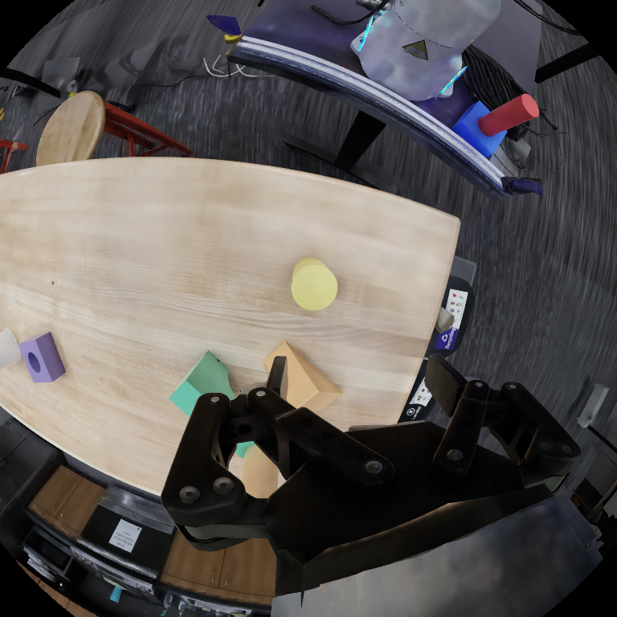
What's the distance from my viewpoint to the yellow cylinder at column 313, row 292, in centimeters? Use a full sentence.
Along the camera's viewing axis, the yellow cylinder at column 313, row 292 is 21.7 cm out.
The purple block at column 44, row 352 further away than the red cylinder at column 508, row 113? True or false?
true
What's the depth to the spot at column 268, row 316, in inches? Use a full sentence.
Seen from the camera, the spot at column 268, row 316 lies at a depth of 11.8 in.
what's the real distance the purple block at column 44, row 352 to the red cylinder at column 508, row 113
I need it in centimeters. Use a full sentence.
The vector from the purple block at column 44, row 352 to the red cylinder at column 508, row 113 has a length of 78.6 cm.
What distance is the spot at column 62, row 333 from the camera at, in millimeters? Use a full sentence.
The distance from the camera to the spot at column 62, row 333 is 296 mm.
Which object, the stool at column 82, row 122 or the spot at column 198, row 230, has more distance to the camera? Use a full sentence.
Comparing the stool at column 82, row 122 with the spot at column 198, row 230, the object at greater depth is the stool at column 82, row 122.
